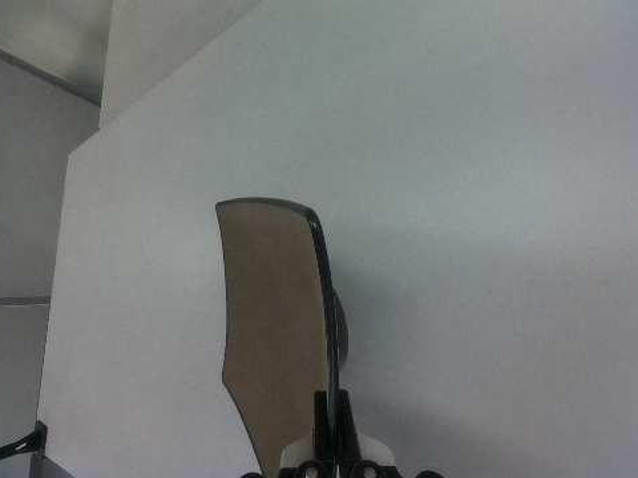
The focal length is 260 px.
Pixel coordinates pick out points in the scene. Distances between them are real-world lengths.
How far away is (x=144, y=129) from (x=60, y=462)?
0.751 metres

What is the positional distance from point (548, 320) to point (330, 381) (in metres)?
0.191

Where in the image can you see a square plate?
[287, 272]

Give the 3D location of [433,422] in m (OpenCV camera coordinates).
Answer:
(0.098, 0.158, 0.228)

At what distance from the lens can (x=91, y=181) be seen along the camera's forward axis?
667 mm

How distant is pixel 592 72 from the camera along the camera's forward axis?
0.208 meters

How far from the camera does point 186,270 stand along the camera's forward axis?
16.57 inches

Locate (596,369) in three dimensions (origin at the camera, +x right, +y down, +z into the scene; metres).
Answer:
(0.190, 0.090, 0.186)

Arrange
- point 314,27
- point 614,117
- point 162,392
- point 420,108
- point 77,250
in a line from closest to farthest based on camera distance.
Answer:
point 614,117 < point 420,108 < point 314,27 < point 162,392 < point 77,250

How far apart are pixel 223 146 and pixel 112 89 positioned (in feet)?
1.795

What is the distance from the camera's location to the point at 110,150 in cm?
62.9

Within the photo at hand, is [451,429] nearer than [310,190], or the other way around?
[451,429]

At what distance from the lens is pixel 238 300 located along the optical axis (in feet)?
0.925

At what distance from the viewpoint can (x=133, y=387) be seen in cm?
45.2

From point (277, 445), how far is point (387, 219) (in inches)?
8.63

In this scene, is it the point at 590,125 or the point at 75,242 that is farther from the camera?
the point at 75,242

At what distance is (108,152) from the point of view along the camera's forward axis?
636mm

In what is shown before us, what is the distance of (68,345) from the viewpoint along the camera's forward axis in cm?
60.5
